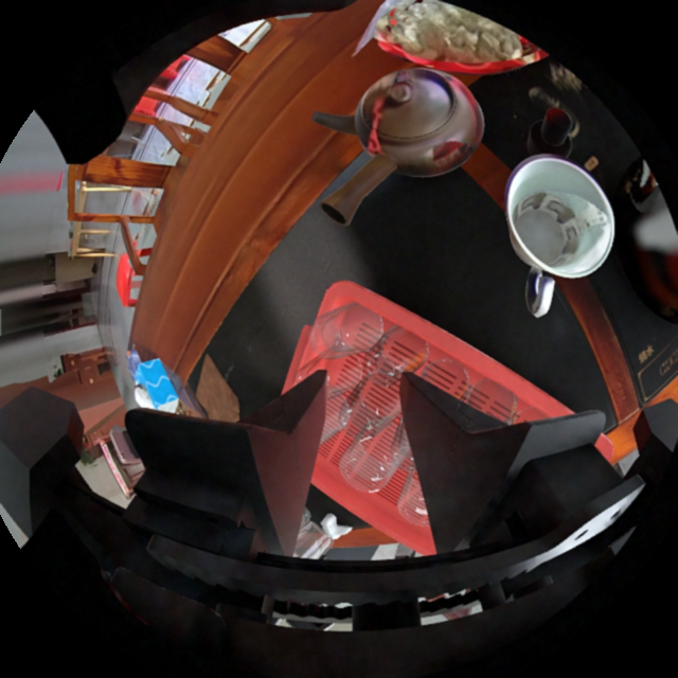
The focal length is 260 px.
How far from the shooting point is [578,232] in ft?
0.421

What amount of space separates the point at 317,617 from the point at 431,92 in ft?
0.905

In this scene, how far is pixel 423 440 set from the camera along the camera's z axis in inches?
3.14

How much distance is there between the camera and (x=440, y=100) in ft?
0.429

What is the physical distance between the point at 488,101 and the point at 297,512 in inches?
13.34

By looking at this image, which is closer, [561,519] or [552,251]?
[561,519]

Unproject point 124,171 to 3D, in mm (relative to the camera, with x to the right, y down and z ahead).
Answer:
(-968, -758, 730)

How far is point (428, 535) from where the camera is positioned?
0.799ft

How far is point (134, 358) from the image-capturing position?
66.5cm

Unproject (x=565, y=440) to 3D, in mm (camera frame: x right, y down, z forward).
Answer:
(46, 20, 36)

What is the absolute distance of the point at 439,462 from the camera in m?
0.067

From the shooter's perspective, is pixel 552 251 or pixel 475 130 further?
pixel 552 251

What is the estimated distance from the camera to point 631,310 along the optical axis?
0.429ft

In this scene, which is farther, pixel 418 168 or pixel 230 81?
pixel 230 81

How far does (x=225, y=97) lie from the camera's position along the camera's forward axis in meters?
0.700

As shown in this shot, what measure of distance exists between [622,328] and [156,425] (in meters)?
0.310

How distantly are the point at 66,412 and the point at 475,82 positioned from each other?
35.9 centimetres
